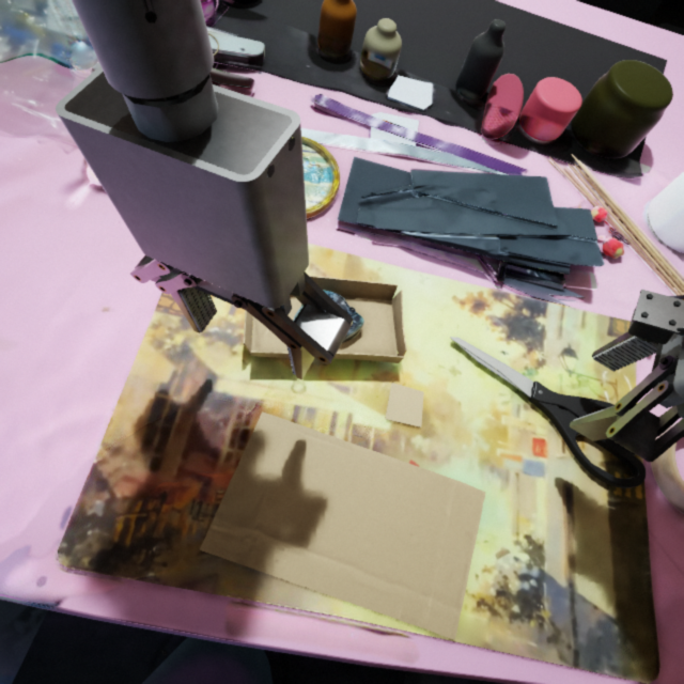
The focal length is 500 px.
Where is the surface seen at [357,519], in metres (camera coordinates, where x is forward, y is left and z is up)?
(0.406, -0.013, -0.145)

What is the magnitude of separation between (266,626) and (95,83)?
36.0 cm

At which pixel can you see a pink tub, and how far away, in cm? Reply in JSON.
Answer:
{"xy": [547, 123], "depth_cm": 60.2}

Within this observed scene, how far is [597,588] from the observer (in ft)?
1.365

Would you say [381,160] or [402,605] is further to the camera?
[381,160]

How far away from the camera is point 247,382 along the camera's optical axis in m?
0.441

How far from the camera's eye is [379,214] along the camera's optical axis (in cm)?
52.5

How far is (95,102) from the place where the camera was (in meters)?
0.209

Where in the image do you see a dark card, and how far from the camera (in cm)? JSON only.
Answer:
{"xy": [492, 189], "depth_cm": 55.7}

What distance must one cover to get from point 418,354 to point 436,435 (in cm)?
7.9

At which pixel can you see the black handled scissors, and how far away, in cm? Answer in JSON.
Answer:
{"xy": [558, 413], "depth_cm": 46.5}

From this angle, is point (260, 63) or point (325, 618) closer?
point (325, 618)

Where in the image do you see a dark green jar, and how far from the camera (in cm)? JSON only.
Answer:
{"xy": [632, 86], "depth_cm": 57.3}

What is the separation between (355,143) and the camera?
57.6 cm

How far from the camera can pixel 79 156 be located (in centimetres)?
51.3

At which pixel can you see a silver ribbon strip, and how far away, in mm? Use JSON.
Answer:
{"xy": [317, 137], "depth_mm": 571}

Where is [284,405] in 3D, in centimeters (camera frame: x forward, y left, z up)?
(43.8, 5.0, -5.6)

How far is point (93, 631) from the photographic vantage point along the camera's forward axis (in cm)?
71.6

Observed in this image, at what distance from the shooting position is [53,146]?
513 mm

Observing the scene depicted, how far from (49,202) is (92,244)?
65mm

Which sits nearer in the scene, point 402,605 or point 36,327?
point 402,605

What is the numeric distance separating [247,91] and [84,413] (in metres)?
0.398

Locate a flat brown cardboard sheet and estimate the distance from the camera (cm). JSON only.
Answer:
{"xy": [310, 483], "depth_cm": 41.2}
